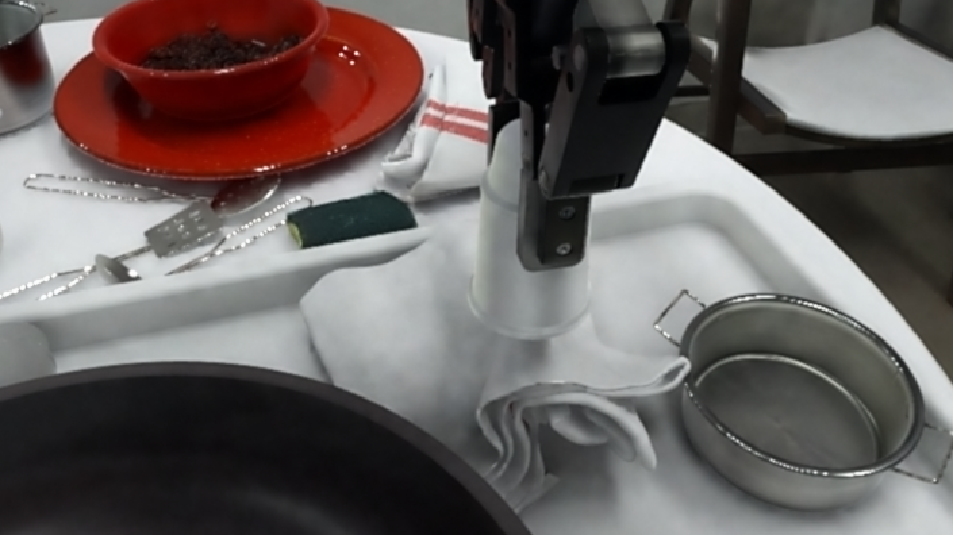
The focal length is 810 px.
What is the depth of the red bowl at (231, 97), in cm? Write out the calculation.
Actual size ≈ 14.3 cm
Edges: (93, 51), (313, 51)
Size in the image = 313 - 93 = 220 px
Distance = focal length × actual size / size in the image = 810 × 14.3 / 220 = 52.6 cm
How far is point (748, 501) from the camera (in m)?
0.335
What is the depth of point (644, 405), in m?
0.374
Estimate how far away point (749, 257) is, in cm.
45.8
